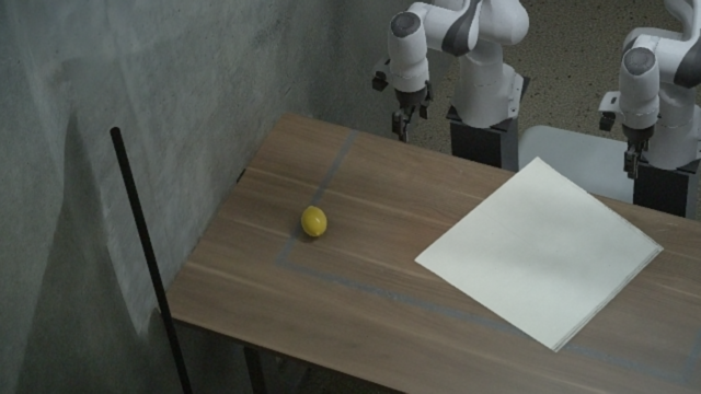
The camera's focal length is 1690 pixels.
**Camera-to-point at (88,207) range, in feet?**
12.1

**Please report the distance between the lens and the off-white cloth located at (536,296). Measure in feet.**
13.3

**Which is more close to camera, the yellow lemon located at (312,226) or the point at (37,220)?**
point at (37,220)

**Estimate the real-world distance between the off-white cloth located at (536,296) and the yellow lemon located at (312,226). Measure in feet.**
1.9

